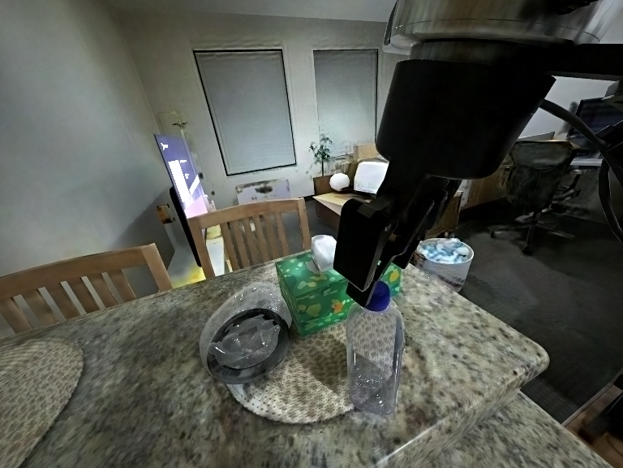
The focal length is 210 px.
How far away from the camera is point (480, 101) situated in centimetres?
9.3

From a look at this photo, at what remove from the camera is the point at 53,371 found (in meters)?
0.376

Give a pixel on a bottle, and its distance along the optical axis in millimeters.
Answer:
[375, 396], 252 millimeters

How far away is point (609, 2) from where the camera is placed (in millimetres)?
72

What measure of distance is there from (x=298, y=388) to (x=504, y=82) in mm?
374

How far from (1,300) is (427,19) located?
0.954m

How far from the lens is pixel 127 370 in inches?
14.45

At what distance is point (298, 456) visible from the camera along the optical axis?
0.247m

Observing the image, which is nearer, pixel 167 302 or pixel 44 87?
pixel 167 302

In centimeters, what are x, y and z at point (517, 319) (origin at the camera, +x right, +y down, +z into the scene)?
(142.3, 59.0, 147.5)

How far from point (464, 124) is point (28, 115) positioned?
175.6cm

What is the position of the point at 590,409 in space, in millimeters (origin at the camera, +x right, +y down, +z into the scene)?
(1312, 824, 1005)

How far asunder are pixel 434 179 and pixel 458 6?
81 millimetres

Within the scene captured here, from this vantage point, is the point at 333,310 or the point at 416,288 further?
the point at 416,288

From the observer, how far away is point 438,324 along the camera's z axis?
1.263 feet

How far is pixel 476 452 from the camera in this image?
31.7 cm

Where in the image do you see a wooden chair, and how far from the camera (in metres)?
[58,272], 0.562 metres

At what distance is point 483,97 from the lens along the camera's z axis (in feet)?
0.302

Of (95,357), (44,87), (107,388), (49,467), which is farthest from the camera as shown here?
(44,87)
